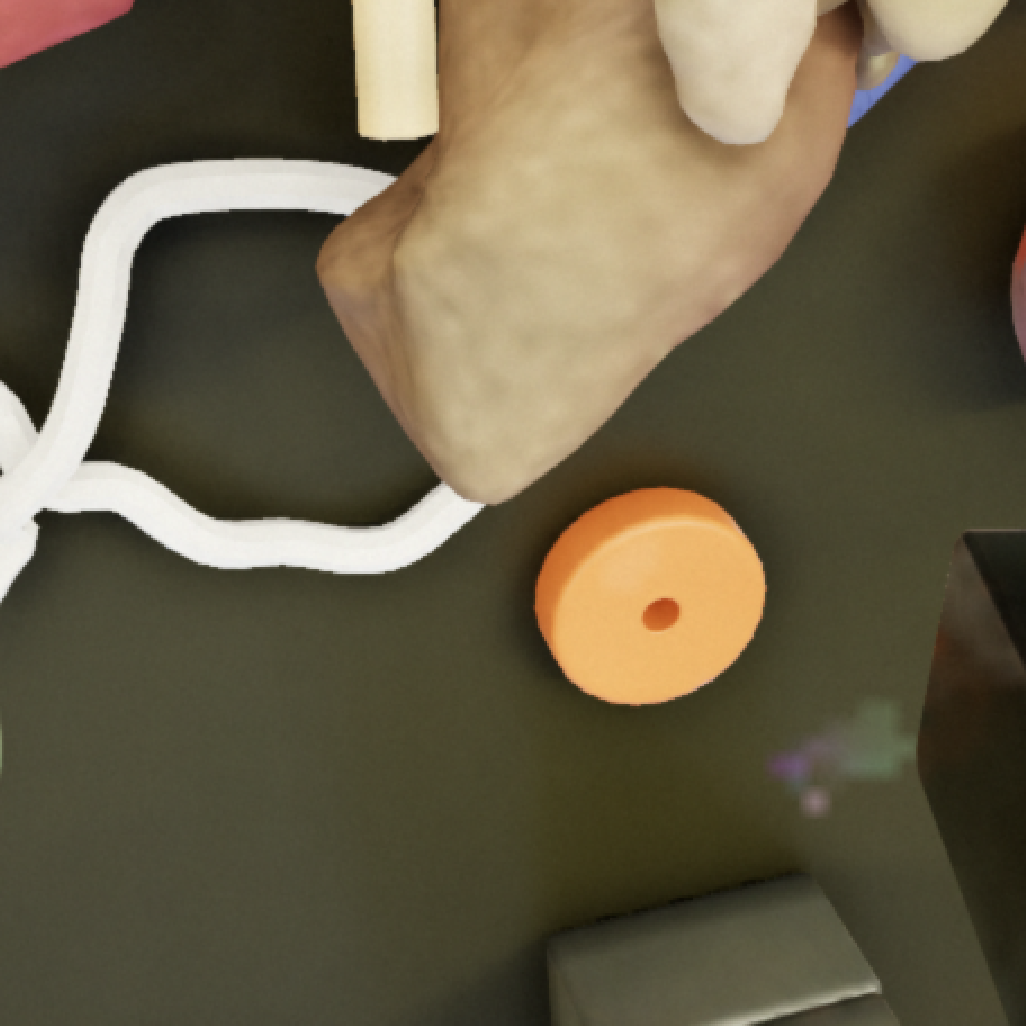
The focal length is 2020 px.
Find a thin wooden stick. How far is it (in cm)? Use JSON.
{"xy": [408, 57], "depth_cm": 18.4}
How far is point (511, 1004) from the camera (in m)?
0.37
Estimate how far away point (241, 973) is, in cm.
34.8
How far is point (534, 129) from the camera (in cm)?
21.1
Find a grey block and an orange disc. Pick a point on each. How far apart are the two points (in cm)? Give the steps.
Grey block: pixel (811, 950), depth ≈ 34.8 cm
Orange disc: pixel (662, 622), depth ≈ 31.8 cm
Offset across the image ≈ 6.6 cm
Depth offset = 34.8 − 31.8 = 3.0 cm
Straight-line distance = √(offset across the image² + depth offset²) = √(6.6² + 3.0²) = 7.2 cm
